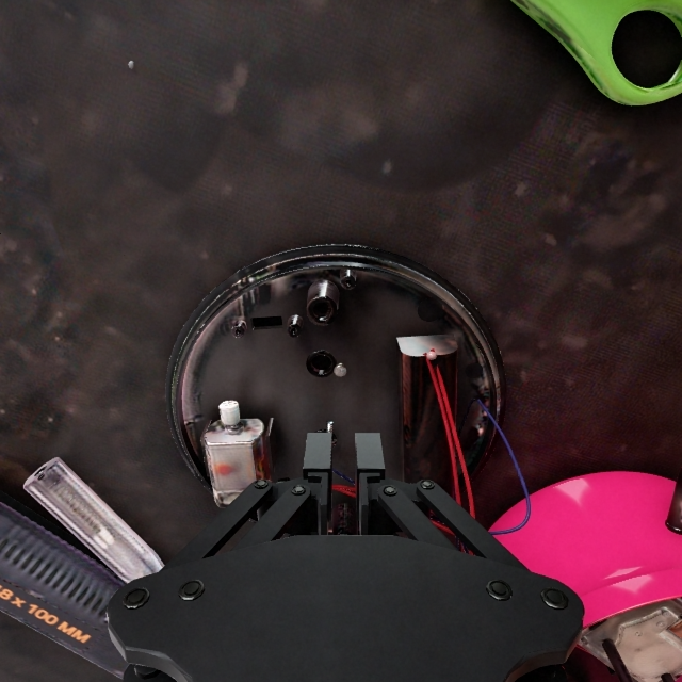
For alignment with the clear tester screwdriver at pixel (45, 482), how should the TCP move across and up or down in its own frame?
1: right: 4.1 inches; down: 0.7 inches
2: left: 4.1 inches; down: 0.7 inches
2

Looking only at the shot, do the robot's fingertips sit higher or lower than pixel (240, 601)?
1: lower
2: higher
2

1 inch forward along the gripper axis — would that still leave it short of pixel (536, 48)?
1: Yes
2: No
2

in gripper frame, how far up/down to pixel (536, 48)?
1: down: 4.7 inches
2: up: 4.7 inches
2

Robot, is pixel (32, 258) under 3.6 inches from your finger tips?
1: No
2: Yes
1

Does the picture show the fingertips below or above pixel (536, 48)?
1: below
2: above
1

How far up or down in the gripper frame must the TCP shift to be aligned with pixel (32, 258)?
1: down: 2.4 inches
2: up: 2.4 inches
2

